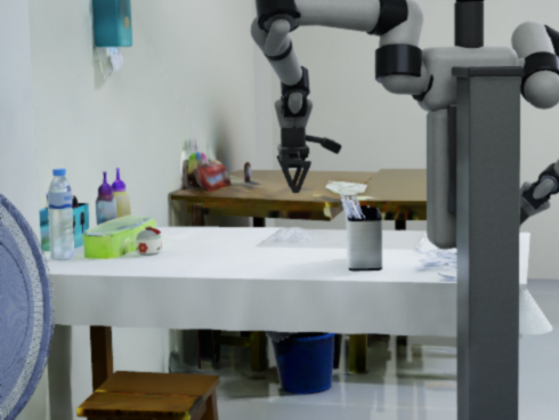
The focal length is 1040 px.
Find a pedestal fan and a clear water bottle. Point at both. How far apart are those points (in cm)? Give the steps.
Pedestal fan: pixel (13, 266), depth ≈ 191.7 cm
Clear water bottle: pixel (61, 202), depth ≈ 269.2 cm
Gap in the image plane ≈ 17.7 cm
Depth gap = 269.2 - 191.7 = 77.5 cm
Straight-line distance = √(gap in the image plane² + depth gap²) = √(17.7² + 77.5²) = 79.5 cm
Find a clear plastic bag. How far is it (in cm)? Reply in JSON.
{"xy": [286, 235], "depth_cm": 292.2}
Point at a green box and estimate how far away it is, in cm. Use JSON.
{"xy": [100, 243], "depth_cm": 271.8}
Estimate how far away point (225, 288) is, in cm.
247.4
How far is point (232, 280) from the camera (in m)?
2.466
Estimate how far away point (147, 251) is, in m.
2.752
